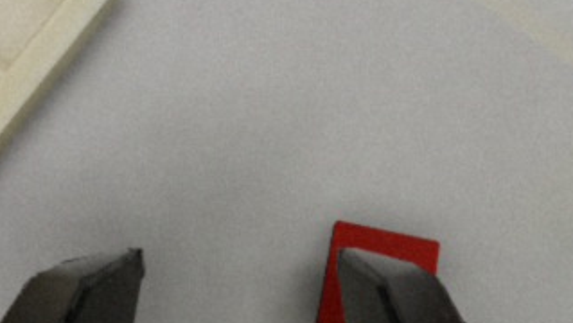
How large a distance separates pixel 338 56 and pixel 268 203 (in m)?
0.043

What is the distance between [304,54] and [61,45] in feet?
0.199

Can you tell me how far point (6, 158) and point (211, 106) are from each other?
5.2 centimetres

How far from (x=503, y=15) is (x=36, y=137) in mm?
124

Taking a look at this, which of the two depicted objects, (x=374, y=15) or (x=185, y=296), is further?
(x=374, y=15)

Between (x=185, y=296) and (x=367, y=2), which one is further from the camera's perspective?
(x=367, y=2)

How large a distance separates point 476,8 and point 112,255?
11.4cm

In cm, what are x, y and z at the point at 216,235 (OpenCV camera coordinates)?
(-1.7, 1.8, 13.1)

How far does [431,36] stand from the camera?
14.8 centimetres

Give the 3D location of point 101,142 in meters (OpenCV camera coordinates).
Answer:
(-0.046, -0.005, 0.135)

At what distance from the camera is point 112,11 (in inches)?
5.68

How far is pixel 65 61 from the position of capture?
13.7 cm

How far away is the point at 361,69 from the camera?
14.4 cm

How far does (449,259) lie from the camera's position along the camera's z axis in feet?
0.436

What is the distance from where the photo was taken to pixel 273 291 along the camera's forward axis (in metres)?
0.128

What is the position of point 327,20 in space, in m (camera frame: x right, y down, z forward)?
(0.011, -0.037, 0.147)

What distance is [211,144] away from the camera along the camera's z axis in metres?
0.137

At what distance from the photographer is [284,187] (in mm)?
135

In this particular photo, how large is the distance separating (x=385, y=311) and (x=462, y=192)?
0.253ft

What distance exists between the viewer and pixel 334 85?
143mm
